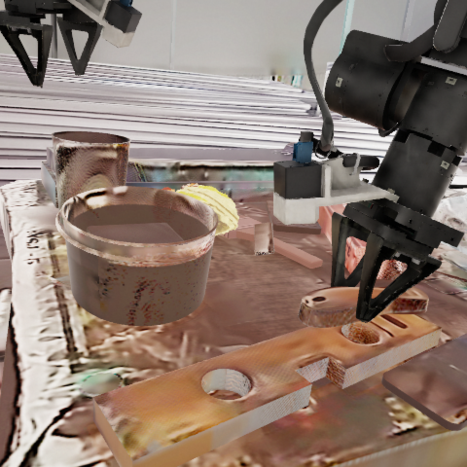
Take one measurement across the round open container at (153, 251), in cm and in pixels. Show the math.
Physical size: about 13.2 cm
Edge pixels: (66, 242), (209, 269)
Size in pixels = sqrt((209 - 66)^2 + (269 - 242)^2) = 146 px
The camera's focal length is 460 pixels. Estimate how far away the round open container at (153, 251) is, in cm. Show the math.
Depth = focal length * physical size / size in pixels = 460 * 13.2 / 146 = 41.6 cm
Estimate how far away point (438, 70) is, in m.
0.363
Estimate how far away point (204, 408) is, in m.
0.291
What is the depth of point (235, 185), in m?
0.837
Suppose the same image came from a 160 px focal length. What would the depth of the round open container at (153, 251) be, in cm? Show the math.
Depth = focal length * physical size / size in pixels = 160 * 13.2 / 146 = 14.5 cm
